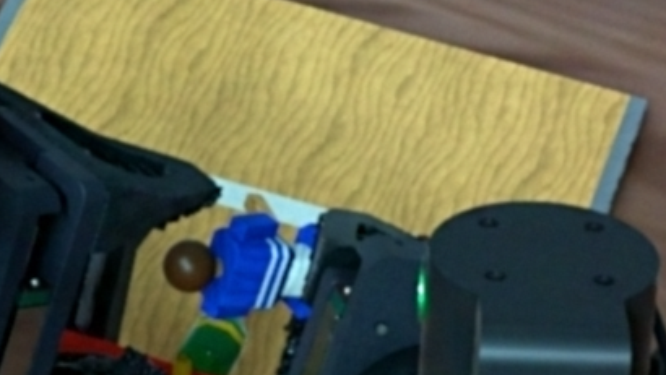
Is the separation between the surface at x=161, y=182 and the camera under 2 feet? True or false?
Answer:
False
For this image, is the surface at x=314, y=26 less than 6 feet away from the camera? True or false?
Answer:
True
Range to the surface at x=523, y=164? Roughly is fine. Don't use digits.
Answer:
Four feet
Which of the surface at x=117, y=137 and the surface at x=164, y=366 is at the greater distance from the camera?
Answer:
The surface at x=117, y=137
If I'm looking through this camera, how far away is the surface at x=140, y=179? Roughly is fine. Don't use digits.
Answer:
Three feet
